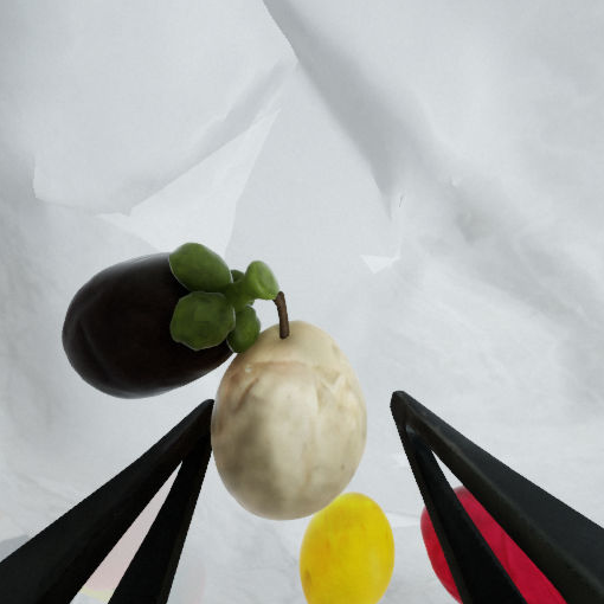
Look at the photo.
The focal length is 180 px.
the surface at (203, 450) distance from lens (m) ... 0.076
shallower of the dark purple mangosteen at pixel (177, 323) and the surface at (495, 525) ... dark purple mangosteen at pixel (177, 323)
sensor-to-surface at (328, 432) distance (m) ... 0.058
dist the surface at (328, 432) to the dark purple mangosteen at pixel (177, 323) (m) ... 0.058
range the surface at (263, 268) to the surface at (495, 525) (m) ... 0.183
